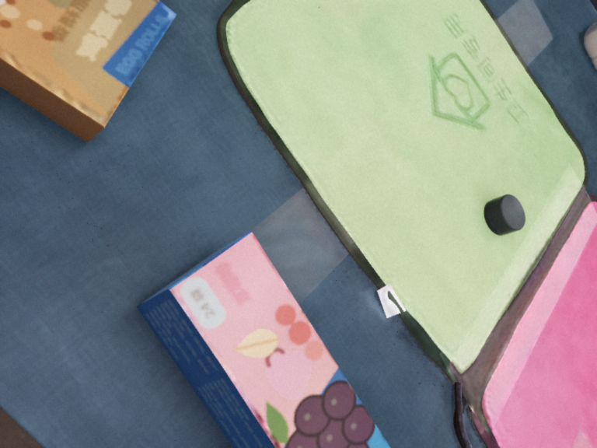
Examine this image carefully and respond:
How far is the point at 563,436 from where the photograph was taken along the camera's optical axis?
0.458 m

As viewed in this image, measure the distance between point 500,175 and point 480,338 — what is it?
0.142 metres

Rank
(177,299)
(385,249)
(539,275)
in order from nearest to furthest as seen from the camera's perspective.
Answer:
(177,299), (385,249), (539,275)

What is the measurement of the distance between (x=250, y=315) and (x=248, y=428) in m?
0.053

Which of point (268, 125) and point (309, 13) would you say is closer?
point (268, 125)

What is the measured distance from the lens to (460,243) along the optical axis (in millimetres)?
451

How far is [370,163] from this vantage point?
1.388ft

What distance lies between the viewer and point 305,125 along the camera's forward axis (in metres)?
0.398

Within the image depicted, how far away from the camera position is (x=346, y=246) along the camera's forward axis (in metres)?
0.391

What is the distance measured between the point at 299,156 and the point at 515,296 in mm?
208

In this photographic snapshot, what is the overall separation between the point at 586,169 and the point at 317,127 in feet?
1.016

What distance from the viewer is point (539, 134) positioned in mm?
546

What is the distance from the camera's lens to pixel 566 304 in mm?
501

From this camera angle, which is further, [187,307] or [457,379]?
[457,379]

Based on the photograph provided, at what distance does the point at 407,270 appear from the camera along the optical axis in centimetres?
41.5

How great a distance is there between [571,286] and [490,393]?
145 millimetres

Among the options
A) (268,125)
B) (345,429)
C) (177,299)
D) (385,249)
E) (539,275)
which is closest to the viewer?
(177,299)

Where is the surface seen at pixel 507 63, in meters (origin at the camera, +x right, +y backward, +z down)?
(0.189, -0.550, -0.144)

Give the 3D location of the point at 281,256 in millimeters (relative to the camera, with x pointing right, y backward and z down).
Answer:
(-10, -364, 19)

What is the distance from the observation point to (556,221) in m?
0.523

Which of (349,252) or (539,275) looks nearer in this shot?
(349,252)

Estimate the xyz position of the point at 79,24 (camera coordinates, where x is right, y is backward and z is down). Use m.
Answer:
(-0.107, -0.298, -0.097)

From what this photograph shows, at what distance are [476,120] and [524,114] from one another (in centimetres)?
6.7
